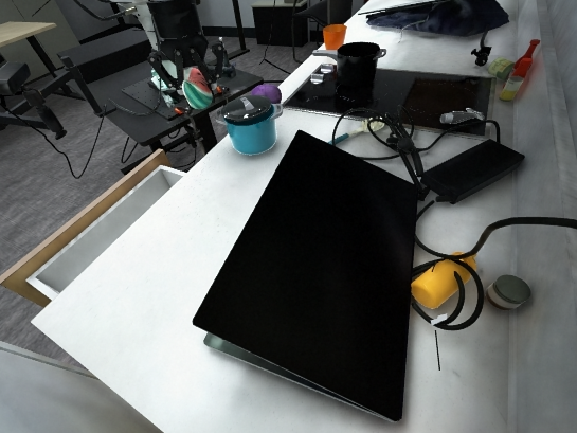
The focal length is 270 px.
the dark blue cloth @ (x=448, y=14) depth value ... 92.6 cm
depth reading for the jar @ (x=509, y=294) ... 33.9 cm
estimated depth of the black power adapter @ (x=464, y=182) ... 47.9 cm
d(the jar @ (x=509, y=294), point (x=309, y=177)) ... 29.2 cm
